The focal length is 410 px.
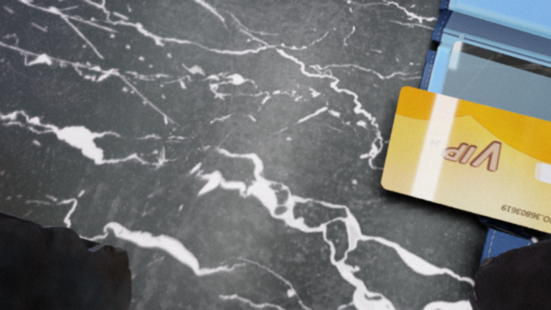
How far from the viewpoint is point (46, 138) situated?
0.207 metres

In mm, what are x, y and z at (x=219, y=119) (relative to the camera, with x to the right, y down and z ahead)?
(-29, -18, 211)

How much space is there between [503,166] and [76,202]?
8.06 inches

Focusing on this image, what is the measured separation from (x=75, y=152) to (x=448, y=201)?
18.2 centimetres

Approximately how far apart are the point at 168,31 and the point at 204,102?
0.158ft

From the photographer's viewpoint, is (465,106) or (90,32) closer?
(465,106)

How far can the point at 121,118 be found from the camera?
21.0cm

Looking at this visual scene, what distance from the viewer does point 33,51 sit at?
0.221m

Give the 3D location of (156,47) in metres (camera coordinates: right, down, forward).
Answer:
(-0.065, -0.059, 0.223)

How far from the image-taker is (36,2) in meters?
0.230

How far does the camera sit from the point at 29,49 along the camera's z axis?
8.73 inches

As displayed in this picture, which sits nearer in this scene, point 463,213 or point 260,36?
point 463,213

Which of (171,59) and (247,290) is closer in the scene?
(247,290)

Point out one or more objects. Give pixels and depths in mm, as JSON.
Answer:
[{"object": "gold credit card", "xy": [512, 181], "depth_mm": 191}]

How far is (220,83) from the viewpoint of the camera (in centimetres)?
21.7

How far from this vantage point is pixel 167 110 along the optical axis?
212mm

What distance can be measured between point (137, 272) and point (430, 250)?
5.40 inches

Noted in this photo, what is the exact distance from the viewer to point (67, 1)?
23.1 cm
